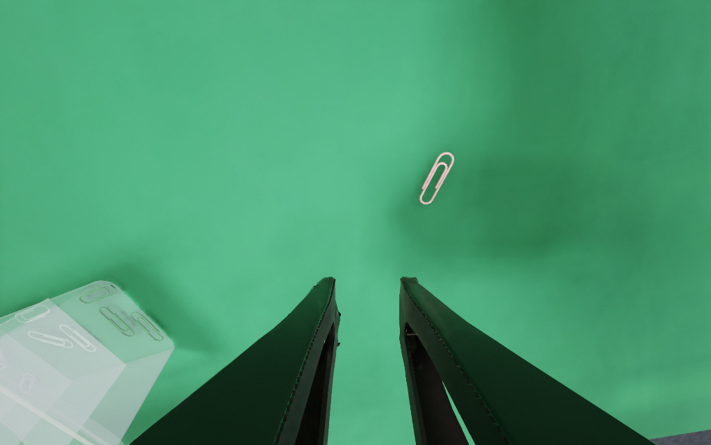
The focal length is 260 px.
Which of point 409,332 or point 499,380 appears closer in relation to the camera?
point 499,380

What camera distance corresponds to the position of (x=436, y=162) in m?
0.13

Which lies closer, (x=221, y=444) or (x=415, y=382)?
(x=221, y=444)

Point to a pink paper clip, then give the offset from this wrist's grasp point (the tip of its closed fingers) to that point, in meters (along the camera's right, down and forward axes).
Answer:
(425, 185), offset (0.032, -0.042, 0.046)

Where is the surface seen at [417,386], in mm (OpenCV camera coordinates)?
(16, 42, 67)

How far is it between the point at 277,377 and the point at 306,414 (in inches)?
1.39

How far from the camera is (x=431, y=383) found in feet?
0.22

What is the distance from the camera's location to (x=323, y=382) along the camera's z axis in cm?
6.7

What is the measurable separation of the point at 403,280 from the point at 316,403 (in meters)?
0.04

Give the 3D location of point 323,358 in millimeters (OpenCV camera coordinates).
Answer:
(-9, 37, 71)

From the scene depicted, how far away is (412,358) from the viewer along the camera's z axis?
7.1 centimetres

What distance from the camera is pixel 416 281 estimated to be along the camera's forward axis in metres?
0.08

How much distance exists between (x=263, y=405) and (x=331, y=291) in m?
0.04

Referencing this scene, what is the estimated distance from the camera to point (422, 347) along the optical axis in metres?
0.07

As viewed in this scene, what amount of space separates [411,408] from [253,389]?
5.1cm

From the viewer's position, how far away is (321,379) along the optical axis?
0.07 m

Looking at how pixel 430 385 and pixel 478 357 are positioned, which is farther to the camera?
pixel 430 385

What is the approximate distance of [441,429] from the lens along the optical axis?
0.200ft
